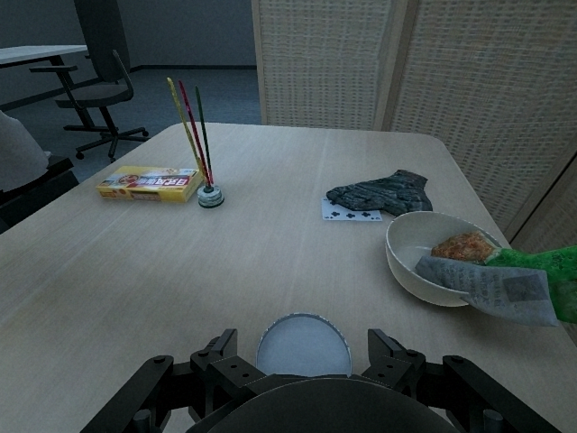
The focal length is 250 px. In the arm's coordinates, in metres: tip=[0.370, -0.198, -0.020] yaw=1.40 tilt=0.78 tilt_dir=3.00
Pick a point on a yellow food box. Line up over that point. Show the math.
Yellow food box: at (133, 182)
Spot straight below the gripper: (301, 379)
Error right in the image ≈ -0.272 m
Error up in the image ≈ 0.287 m
Image right, in the arm's axes = (cos(yaw), sin(yaw)) = (cos(1.40), sin(1.40)) = (0.170, 0.985)
Image up, in the arm's axes = (-sin(yaw), cos(yaw)) = (-0.985, 0.170)
Move = error right × image right + error up × image up = -0.272 × (0.170, 0.985) + 0.287 × (-0.985, 0.170) = (-0.329, -0.219) m
Goal = tip + move = (0.370, -0.198) + (-0.329, -0.219) = (0.041, -0.417) m
Distance to move = √((-0.329)² + (-0.219)²) = 0.395 m
Lined up already (within 0.02 m)? 0.395 ≥ 0.02, so no
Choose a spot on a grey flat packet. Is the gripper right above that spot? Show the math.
Grey flat packet: at (489, 296)
Spot straight below the gripper: (301, 379)
Error right in the image ≈ 0.150 m
Error up in the image ≈ 0.038 m
Image right, in the arm's axes = (cos(yaw), sin(yaw)) = (cos(1.40), sin(1.40)) = (0.170, 0.985)
Image up, in the arm's axes = (-sin(yaw), cos(yaw)) = (-0.985, 0.170)
Move = error right × image right + error up × image up = 0.150 × (0.170, 0.985) + 0.038 × (-0.985, 0.170) = (-0.012, 0.154) m
Goal = tip + move = (0.370, -0.198) + (-0.012, 0.154) = (0.358, -0.044) m
Distance to move = √((-0.012)² + 0.154²) = 0.154 m
Lined up (within 0.02 m)? 0.154 ≥ 0.02, so no
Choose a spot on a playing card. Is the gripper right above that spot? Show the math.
Playing card: at (343, 213)
Spot straight below the gripper: (301, 379)
Error right in the image ≈ 0.072 m
Error up in the image ≈ 0.223 m
Image right, in the arm's axes = (cos(yaw), sin(yaw)) = (cos(1.40), sin(1.40)) = (0.170, 0.985)
Image up, in the arm's axes = (-sin(yaw), cos(yaw)) = (-0.985, 0.170)
Move = error right × image right + error up × image up = 0.072 × (0.170, 0.985) + 0.223 × (-0.985, 0.170) = (-0.207, 0.109) m
Goal = tip + move = (0.370, -0.198) + (-0.207, 0.109) = (0.163, -0.089) m
Distance to move = √((-0.207)² + 0.109²) = 0.234 m
Lined up (within 0.02 m)? 0.234 ≥ 0.02, so no
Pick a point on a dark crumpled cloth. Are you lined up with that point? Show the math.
Dark crumpled cloth: at (376, 192)
Spot straight below the gripper: (301, 379)
Error right in the image ≈ 0.127 m
Error up in the image ≈ 0.253 m
Image right, in the arm's axes = (cos(yaw), sin(yaw)) = (cos(1.40), sin(1.40)) = (0.170, 0.985)
Image up, in the arm's axes = (-sin(yaw), cos(yaw)) = (-0.985, 0.170)
Move = error right × image right + error up × image up = 0.127 × (0.170, 0.985) + 0.253 × (-0.985, 0.170) = (-0.228, 0.168) m
Goal = tip + move = (0.370, -0.198) + (-0.228, 0.168) = (0.142, -0.030) m
Distance to move = √((-0.228)² + 0.168²) = 0.283 m
Lined up (within 0.02 m)? 0.283 ≥ 0.02, so no
